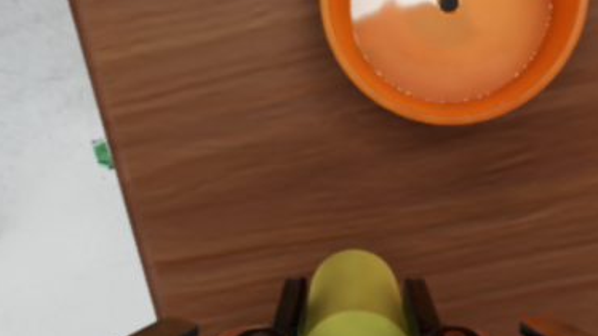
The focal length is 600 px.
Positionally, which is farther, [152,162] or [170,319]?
[152,162]

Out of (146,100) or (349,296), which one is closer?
(349,296)

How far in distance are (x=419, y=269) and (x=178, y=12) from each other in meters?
0.14

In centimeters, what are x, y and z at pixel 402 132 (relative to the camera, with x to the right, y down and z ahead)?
(4.1, -1.4, 23.8)

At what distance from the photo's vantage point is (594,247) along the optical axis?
0.782 ft

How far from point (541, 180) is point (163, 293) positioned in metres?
0.16

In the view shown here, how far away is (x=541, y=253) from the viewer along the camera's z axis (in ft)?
0.79

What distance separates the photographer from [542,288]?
0.800 ft

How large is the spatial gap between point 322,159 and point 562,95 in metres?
0.10

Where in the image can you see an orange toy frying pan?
(456, 37)

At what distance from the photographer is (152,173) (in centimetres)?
25.3

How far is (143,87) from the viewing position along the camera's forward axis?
24.7 centimetres

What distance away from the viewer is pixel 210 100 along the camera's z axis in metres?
0.24

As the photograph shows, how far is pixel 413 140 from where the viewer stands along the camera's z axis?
0.24 m

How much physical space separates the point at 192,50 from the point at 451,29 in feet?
0.33

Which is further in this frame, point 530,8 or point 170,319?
point 530,8

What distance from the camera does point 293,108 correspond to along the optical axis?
0.24 m

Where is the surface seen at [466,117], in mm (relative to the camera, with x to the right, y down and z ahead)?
(57, -17, 200)
